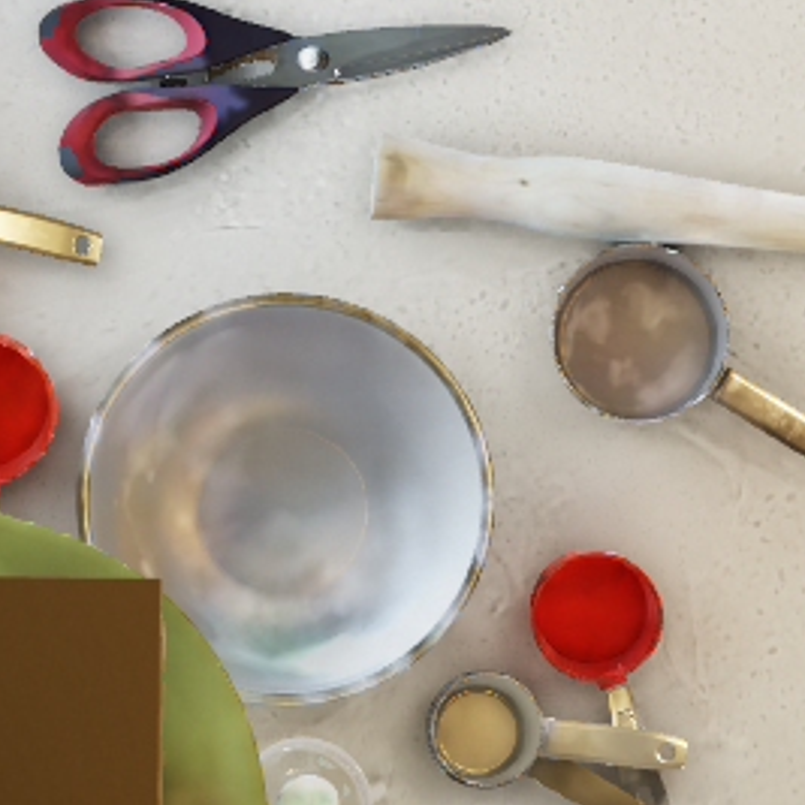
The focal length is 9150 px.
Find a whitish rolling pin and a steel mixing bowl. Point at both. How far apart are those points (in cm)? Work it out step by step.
Whitish rolling pin: at (571, 188), depth ≈ 440.1 cm
Steel mixing bowl: at (312, 462), depth ≈ 441.8 cm
Gap in the image plane ≈ 18.3 cm
Depth gap = 441.8 - 440.1 = 1.7 cm
Distance = sqrt(gap in the image plane^2 + depth gap^2) = sqrt(18.3^2 + 1.7^2) = 18.4 cm
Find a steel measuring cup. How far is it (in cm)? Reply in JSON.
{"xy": [670, 348], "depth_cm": 443.8}
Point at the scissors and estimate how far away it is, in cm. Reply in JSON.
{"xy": [293, 55], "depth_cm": 442.2}
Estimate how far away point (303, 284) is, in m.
4.424
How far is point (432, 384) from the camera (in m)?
4.370
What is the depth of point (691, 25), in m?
4.451
